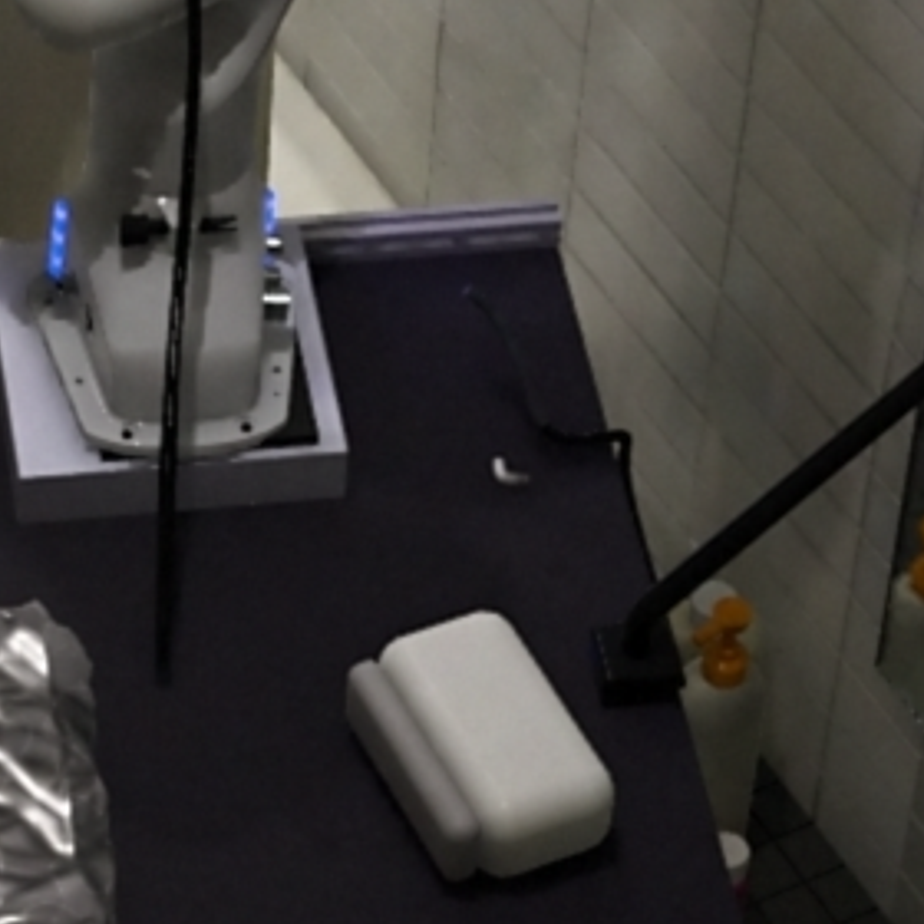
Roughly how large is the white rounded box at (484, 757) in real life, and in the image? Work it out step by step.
Physical span ≈ 17.3 cm
Endpoints: (409, 636), (548, 861)
Span in the image = √((548 − 409)² + (861 − 636)²) = 264 px
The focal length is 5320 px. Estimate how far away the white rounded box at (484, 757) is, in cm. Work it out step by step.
Depth = focal length × physical span ÷ span in the image = 5320 × 17.3 ÷ 264 = 348.6 cm
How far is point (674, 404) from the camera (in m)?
4.524
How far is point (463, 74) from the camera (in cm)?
471.3
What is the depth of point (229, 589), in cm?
349.8
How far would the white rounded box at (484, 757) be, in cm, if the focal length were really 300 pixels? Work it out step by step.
Depth = focal length × physical span ÷ span in the image = 300 × 17.3 ÷ 264 = 19.7 cm
